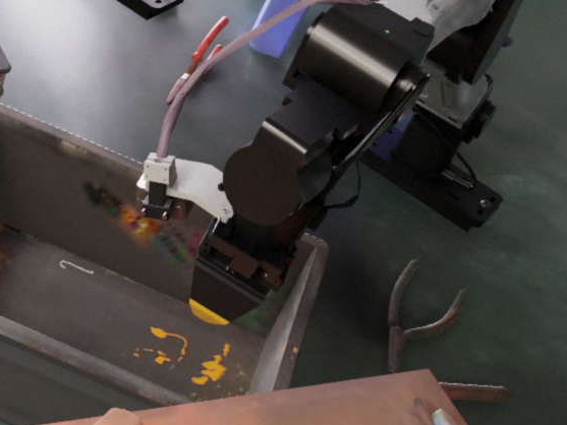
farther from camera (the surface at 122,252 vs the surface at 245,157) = the surface at 122,252
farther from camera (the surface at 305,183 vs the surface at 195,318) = the surface at 195,318
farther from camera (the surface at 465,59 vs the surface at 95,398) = the surface at 465,59
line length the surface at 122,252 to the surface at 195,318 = 3.6 in
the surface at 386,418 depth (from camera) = 36.3 in
